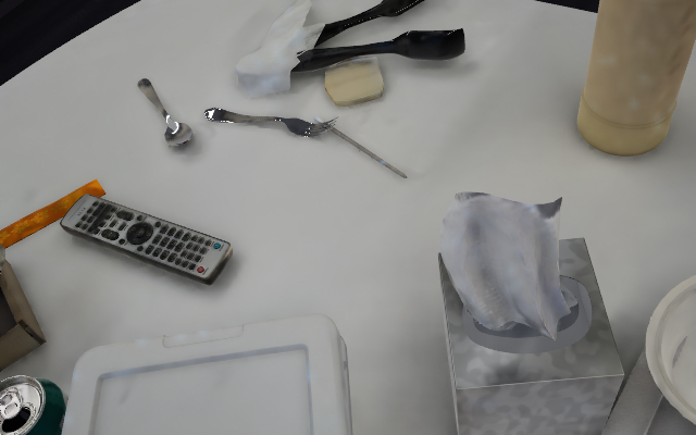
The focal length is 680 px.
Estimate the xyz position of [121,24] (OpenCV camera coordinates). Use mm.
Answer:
(-335, -285, 1002)

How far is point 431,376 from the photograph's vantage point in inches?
23.51

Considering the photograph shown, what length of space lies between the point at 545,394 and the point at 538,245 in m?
0.114

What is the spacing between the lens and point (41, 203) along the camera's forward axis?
80.0 centimetres

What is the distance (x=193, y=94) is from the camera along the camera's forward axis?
0.880 meters

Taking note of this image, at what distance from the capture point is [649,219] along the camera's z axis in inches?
26.03

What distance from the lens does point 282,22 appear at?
34.96 inches

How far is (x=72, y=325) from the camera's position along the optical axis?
68.8 cm

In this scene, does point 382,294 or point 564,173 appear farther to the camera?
point 564,173

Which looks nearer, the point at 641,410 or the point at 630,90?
the point at 641,410

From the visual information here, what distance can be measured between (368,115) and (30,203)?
1.356 feet

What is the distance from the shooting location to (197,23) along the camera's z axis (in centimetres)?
97.4

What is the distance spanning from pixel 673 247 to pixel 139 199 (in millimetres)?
567

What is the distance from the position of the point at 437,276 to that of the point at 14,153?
0.568 meters

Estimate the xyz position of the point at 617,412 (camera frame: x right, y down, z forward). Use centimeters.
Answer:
(21.0, 15.2, 52.8)

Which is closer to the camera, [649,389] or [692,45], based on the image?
[649,389]

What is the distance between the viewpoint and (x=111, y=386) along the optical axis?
496mm
